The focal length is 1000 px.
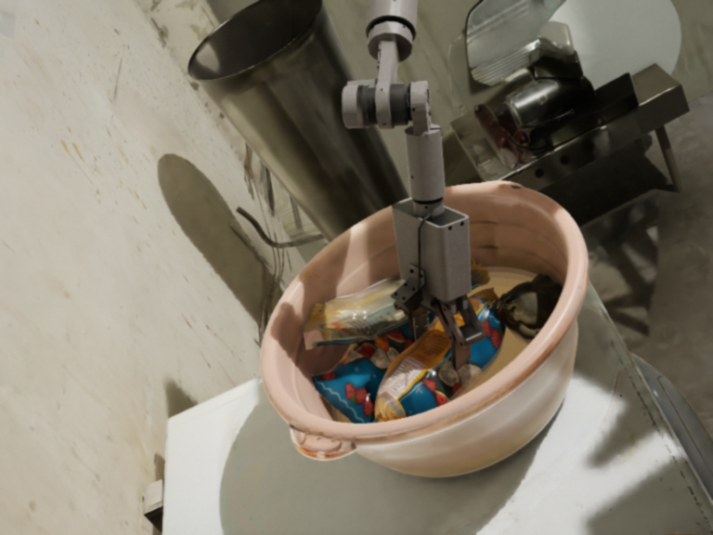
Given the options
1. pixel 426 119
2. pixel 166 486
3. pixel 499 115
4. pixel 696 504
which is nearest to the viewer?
pixel 696 504

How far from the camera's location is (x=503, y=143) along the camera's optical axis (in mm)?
2573

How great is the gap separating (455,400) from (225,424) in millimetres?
511

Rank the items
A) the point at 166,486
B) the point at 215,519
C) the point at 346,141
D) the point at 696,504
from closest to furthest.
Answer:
the point at 696,504 < the point at 215,519 < the point at 166,486 < the point at 346,141

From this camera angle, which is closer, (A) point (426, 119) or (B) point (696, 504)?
(B) point (696, 504)

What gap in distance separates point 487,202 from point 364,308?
0.687 ft

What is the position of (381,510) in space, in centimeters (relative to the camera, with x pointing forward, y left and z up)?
(116.9, -2.9, -28.5)

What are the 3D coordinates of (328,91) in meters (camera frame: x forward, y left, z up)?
(1.919, 0.055, 0.339)

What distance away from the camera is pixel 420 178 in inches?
43.14

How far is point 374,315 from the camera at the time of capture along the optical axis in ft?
4.207

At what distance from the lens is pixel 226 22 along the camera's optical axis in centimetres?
206.6

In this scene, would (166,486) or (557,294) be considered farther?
(166,486)

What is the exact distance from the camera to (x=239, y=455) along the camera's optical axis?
1353 millimetres

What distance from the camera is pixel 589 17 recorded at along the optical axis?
8.548 ft

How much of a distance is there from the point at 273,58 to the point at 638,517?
112.5 cm

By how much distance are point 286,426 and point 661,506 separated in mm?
533

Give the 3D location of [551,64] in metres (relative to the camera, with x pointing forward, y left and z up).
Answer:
(2.561, -0.503, 0.522)

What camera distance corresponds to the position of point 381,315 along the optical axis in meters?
1.279

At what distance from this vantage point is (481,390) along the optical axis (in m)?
0.996

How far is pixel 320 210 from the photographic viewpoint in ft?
6.829

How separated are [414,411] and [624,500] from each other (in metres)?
0.254

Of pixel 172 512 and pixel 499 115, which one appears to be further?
pixel 499 115

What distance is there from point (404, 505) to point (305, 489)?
0.150 m
